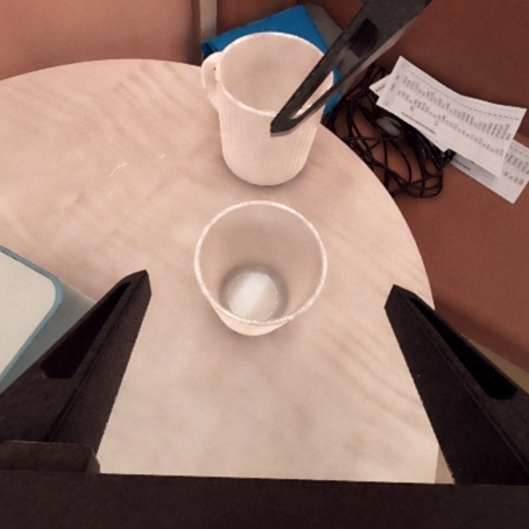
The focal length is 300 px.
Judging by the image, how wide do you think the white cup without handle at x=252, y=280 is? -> 72 millimetres.
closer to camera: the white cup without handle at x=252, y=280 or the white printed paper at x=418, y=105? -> The white cup without handle.
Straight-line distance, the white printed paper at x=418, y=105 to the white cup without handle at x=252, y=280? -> 666 millimetres.
